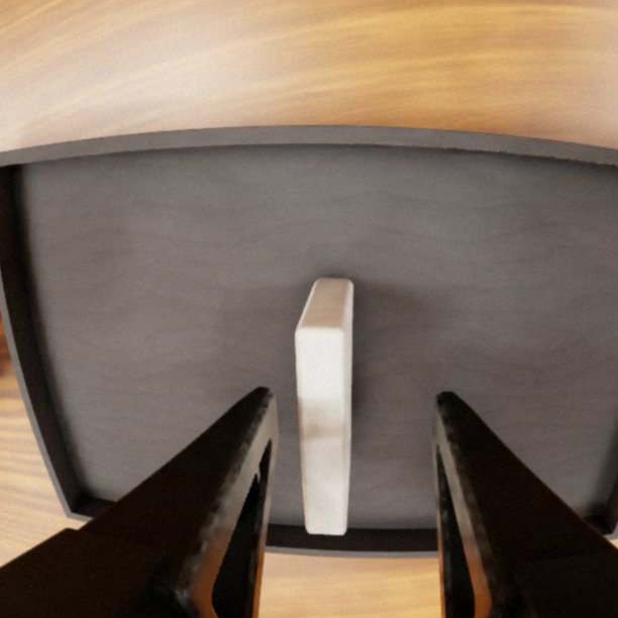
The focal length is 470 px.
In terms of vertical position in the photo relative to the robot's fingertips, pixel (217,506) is further down.
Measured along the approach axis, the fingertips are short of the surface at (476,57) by 4.9 cm.
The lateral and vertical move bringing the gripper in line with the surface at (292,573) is 2.8 cm left and 10.5 cm down.
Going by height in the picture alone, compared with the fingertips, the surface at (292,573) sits lower.
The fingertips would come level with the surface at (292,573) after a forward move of 0.9 cm.
